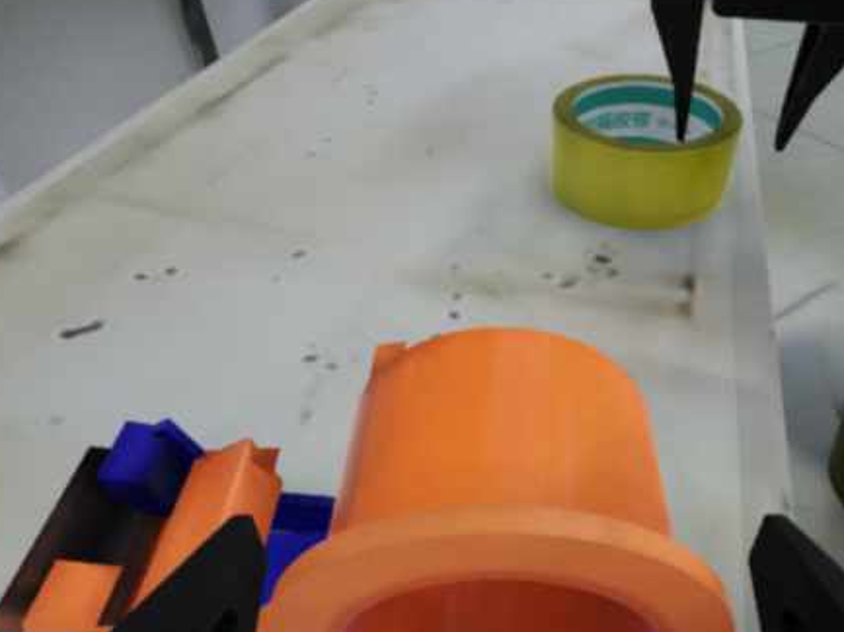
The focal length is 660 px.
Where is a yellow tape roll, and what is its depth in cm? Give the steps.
Position in the image: (614, 162)
Edge pixels: (549, 152), (734, 152)
Span in pixels = 734 - 549 = 185 px
Real span ≈ 9.1 cm
Depth = focal length * real span / span in pixels = 660 * 9.1 / 185 = 32.5 cm
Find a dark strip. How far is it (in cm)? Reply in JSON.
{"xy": [186, 6], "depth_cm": 65.5}
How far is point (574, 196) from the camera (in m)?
0.335
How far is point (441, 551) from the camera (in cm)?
10.1
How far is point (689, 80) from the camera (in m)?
0.297
